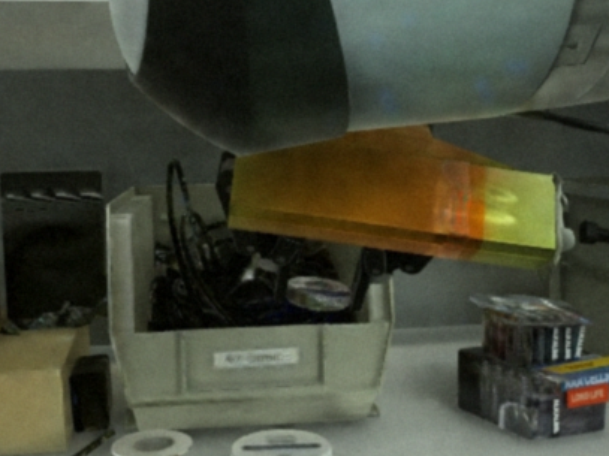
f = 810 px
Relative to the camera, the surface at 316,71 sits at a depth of 201mm.
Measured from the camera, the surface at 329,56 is 199mm away.
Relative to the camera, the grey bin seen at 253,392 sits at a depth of 588mm.
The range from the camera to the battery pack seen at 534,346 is 613mm.
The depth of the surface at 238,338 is 589mm.
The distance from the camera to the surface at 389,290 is 602mm.
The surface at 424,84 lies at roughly 218mm from the camera.
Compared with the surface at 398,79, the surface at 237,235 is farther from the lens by 243mm.
